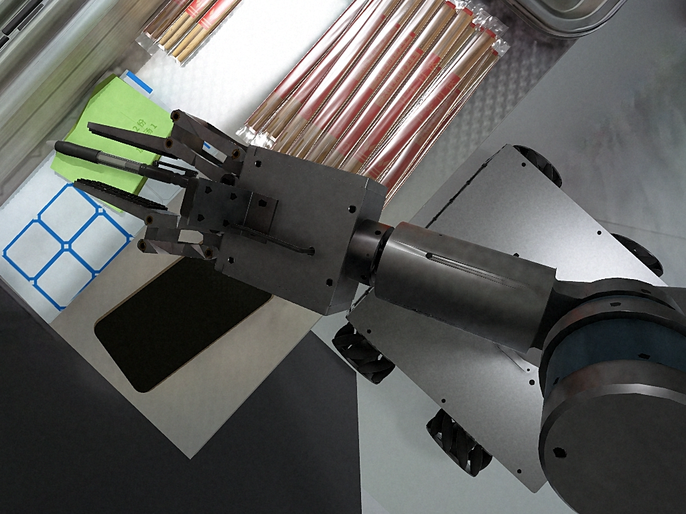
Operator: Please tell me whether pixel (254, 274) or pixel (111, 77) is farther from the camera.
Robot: Pixel (111, 77)
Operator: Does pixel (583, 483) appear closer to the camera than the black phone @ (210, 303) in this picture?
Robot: Yes
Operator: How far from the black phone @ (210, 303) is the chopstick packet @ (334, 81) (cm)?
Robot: 21.4 centimeters
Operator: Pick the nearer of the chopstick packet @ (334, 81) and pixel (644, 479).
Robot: Pixel (644, 479)
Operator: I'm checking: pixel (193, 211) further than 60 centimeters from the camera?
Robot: No
